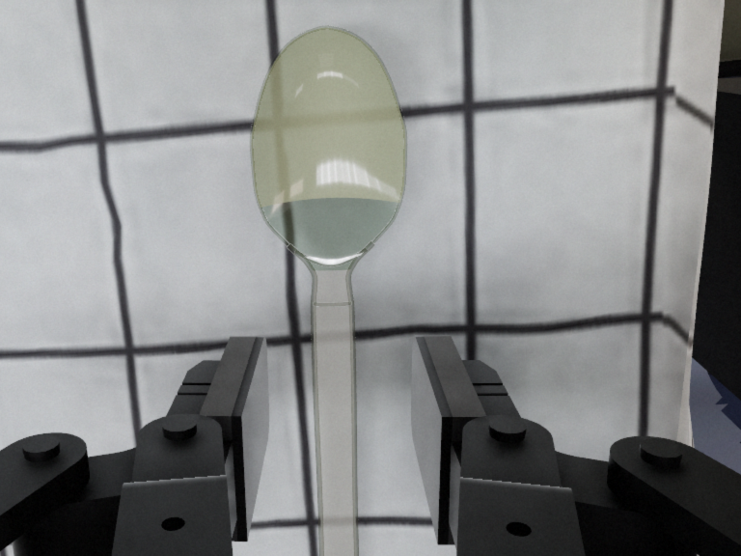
How far is the translucent spoon at (320, 167) displaced sideways from the gripper fingers?
0.5 centimetres left
Up or down, and how much, to bring the fingers in line with the translucent spoon at (320, 167) in the wrist camera picture?
4.0 centimetres up
left or right of the gripper, the spot at pixel (723, 199)?
right
What lateral offset do the fingertips have to make up to be aligned with the spot at pixel (736, 273)?
19.1 centimetres right
Along the viewing direction, how far away is the translucent spoon at (320, 167)?
16.3 centimetres
